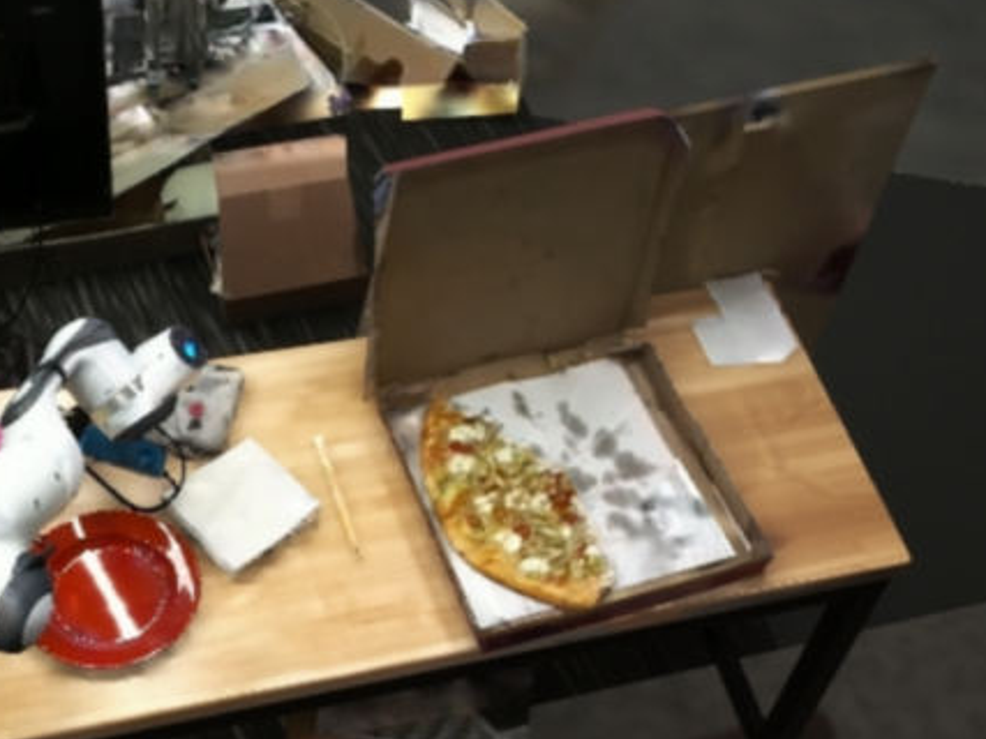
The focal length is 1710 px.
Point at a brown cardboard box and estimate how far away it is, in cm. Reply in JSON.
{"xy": [319, 262], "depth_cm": 394.1}
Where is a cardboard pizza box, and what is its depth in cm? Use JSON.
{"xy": [513, 215], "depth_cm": 260.8}
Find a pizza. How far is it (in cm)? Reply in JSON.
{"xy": [483, 479], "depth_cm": 262.9}
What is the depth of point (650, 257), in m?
2.725
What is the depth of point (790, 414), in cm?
280.8
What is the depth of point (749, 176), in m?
2.808
